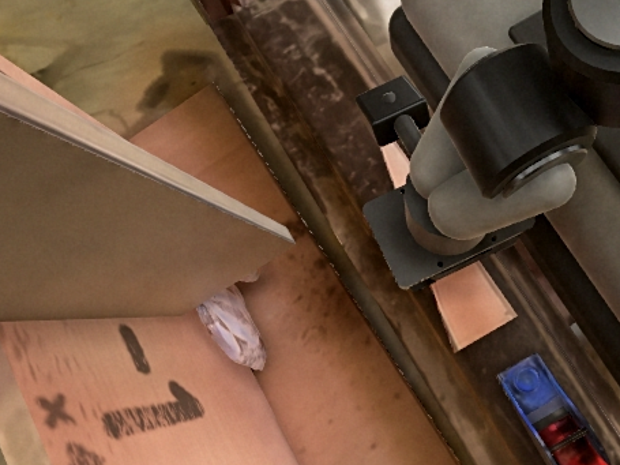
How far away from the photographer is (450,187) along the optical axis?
236 millimetres

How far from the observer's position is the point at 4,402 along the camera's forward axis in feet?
0.816

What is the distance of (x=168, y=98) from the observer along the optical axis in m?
0.655

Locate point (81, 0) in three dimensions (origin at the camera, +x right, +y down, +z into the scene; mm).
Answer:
(-306, -317, 728)

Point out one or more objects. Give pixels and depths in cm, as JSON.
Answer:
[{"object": "tan wooden strip", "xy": [461, 310], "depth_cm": 37.1}]

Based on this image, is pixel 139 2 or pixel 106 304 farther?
pixel 139 2

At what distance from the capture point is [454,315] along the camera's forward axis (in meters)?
0.371

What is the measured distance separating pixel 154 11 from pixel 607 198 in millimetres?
631

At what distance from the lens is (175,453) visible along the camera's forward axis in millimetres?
318

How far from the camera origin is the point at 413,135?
0.303 meters

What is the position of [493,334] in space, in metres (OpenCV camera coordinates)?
(0.170, 0.095, 0.404)

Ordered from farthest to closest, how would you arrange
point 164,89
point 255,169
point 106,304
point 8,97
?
point 164,89 → point 255,169 → point 106,304 → point 8,97

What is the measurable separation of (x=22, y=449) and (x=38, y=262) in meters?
0.091

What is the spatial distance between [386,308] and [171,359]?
0.194 meters

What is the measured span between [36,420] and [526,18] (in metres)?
0.412

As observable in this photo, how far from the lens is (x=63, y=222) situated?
0.688 feet

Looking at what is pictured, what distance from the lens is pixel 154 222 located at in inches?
9.85

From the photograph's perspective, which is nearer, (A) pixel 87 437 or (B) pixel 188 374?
(A) pixel 87 437
